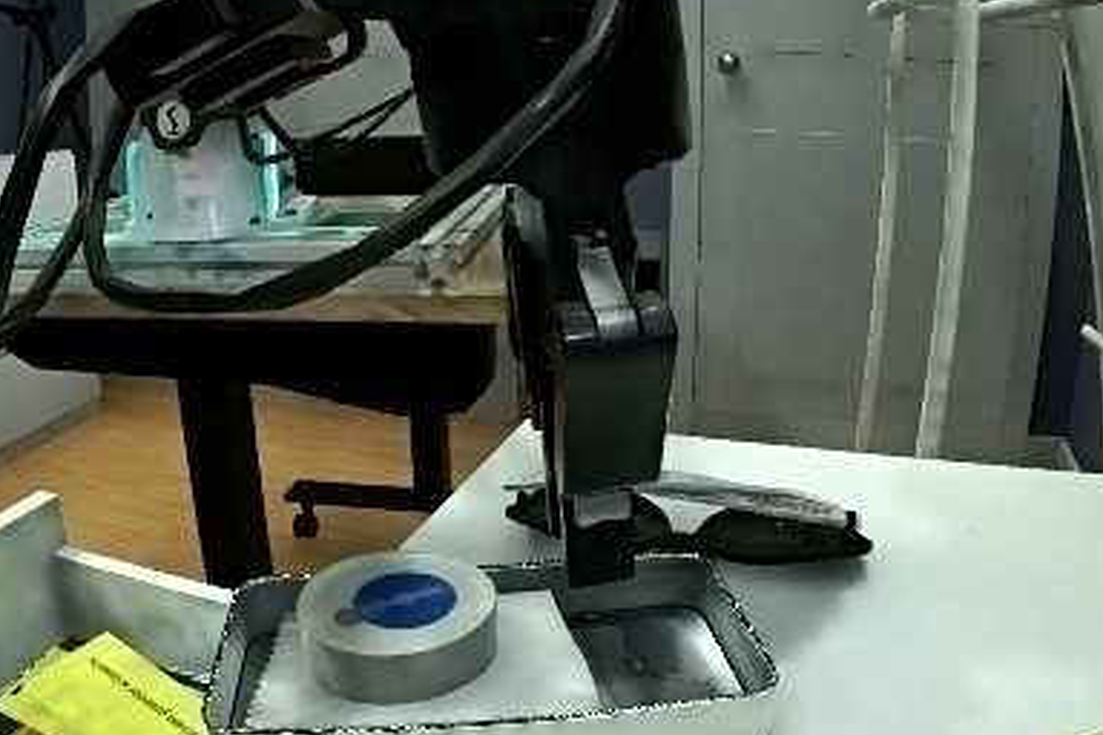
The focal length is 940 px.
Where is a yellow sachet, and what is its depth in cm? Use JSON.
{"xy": [27, 713], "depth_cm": 42.3}
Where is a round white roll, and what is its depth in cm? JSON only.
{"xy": [417, 615], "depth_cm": 24.3}
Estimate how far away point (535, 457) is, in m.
0.440
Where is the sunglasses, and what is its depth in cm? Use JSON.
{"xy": [828, 532], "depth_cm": 34.5}
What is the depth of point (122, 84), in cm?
16.6
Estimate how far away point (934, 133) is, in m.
1.976
